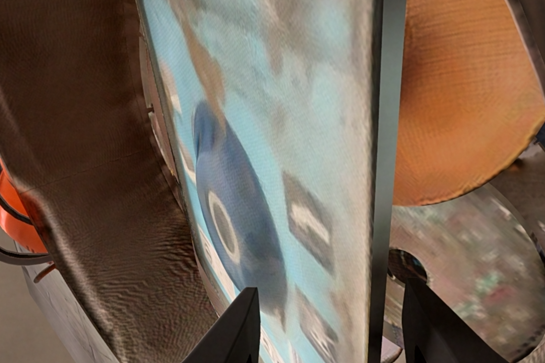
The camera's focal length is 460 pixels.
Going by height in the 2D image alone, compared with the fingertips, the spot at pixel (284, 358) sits lower.
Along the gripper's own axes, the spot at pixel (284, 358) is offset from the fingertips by 1.4 centimeters left, 5.3 centimeters down and 2.5 centimeters forward.
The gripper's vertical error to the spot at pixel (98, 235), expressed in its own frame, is 9.5 centimeters down.
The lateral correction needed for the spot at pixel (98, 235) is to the left.
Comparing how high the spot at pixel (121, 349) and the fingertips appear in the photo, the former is lower.
